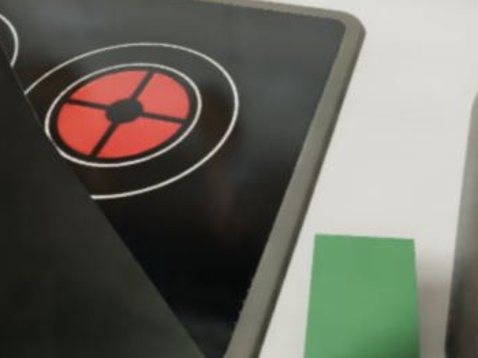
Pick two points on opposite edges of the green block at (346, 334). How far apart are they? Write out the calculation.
Physical span ≈ 2.6 cm
Edge pixels: (306, 332), (419, 338)
Apparent span = √((419 - 306)² + (338 - 332)²) = 113 px
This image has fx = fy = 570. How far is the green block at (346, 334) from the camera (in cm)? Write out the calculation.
Distance = focal length × physical span / apparent span = 570 × 2.6 / 113 = 13.1 cm
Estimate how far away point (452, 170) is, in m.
0.215
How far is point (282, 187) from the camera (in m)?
0.204
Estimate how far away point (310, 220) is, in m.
0.199
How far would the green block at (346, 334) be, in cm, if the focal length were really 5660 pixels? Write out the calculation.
Distance = focal length × physical span / apparent span = 5660 × 2.6 / 113 = 130.2 cm
